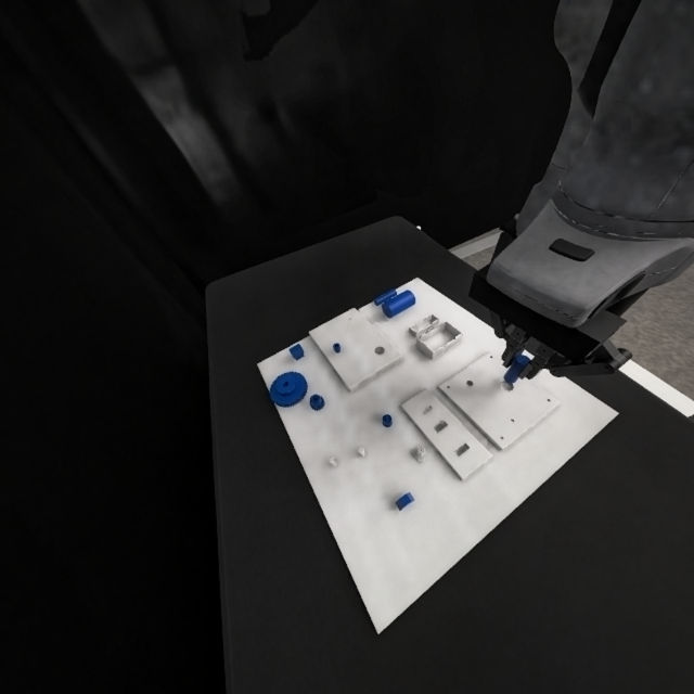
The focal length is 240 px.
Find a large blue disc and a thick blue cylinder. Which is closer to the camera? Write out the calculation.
Large blue disc: at (294, 385), depth ≈ 39.1 cm
Thick blue cylinder: at (400, 306), depth ≈ 46.0 cm
Comparison: 39.1 < 46.0
Answer: large blue disc
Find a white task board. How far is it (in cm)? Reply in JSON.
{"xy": [383, 368], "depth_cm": 39.8}
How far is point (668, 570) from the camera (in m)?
0.23
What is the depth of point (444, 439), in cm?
32.1
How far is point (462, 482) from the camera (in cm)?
29.7
